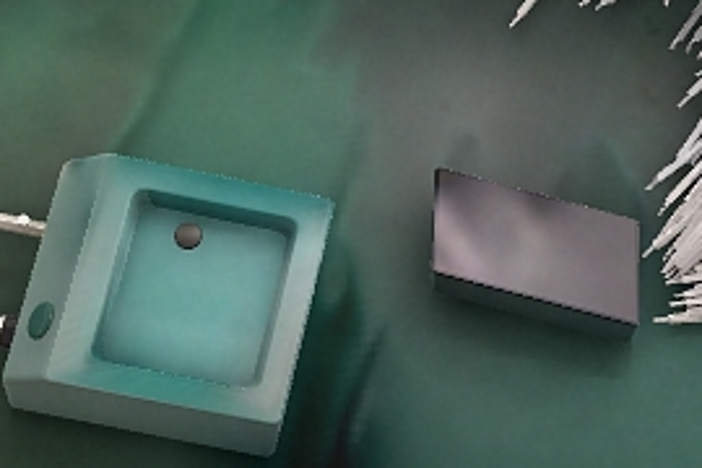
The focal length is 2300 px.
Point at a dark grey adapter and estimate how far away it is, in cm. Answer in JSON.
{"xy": [469, 245], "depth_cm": 95.8}
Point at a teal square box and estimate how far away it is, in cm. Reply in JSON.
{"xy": [159, 263], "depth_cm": 91.5}
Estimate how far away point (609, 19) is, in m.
1.046
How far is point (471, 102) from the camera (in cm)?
102.1
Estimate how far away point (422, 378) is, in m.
0.977
